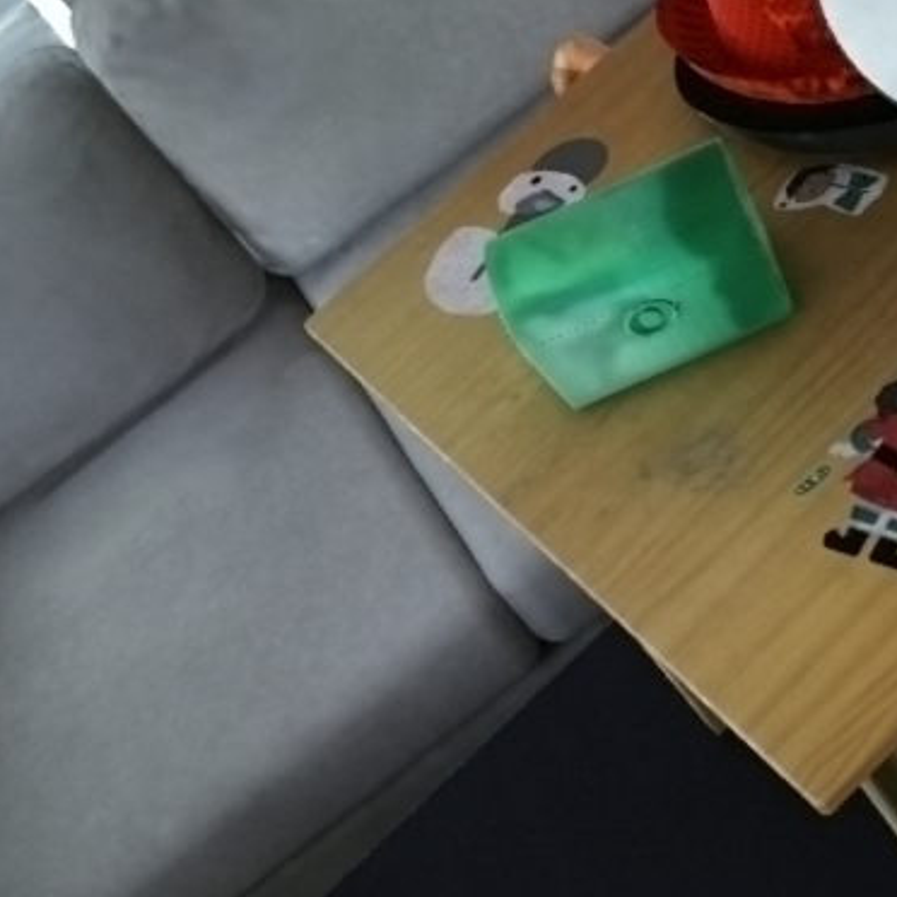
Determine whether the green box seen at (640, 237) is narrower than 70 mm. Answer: nope
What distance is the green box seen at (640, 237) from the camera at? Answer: It's roughly 896 mm from the lens.
